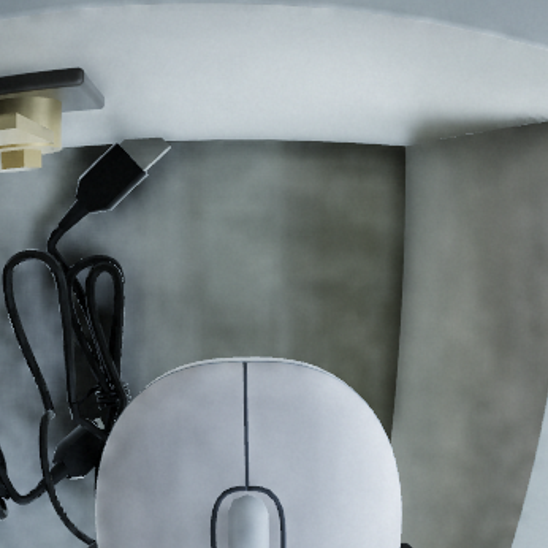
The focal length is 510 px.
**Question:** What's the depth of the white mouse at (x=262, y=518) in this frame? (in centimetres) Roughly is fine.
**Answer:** Maybe 7 cm.

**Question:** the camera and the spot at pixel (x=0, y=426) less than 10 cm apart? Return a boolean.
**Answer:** false

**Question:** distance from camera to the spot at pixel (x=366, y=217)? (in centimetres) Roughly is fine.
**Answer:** It's roughly 18 cm from the lens.

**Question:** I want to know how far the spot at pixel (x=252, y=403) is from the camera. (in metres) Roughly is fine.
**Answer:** 0.08 m or so.

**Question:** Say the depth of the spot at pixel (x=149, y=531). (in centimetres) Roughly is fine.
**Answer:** 7 cm from the camera.

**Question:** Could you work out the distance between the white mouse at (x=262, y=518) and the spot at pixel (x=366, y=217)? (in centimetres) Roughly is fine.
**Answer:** Estimated: 13 cm.

